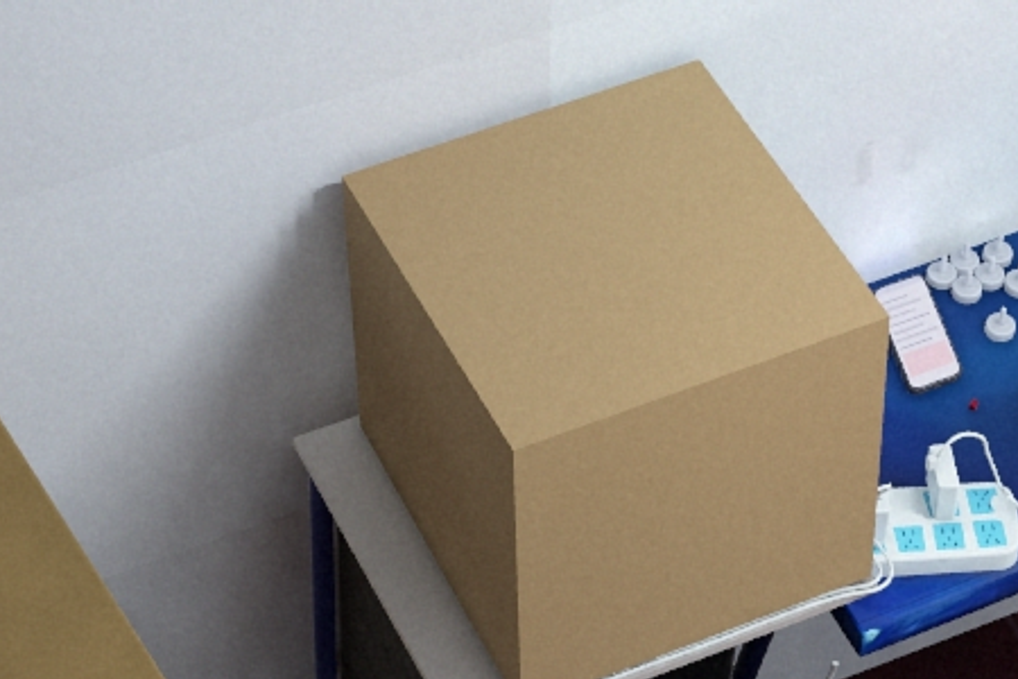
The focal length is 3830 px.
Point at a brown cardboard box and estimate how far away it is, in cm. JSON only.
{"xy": [709, 356], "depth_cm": 346.5}
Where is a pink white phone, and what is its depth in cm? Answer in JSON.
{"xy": [935, 356], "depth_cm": 407.2}
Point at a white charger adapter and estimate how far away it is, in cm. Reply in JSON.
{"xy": [942, 508], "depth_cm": 389.1}
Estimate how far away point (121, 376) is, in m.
3.712
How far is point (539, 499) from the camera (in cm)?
344.7
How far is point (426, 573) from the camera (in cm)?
376.0
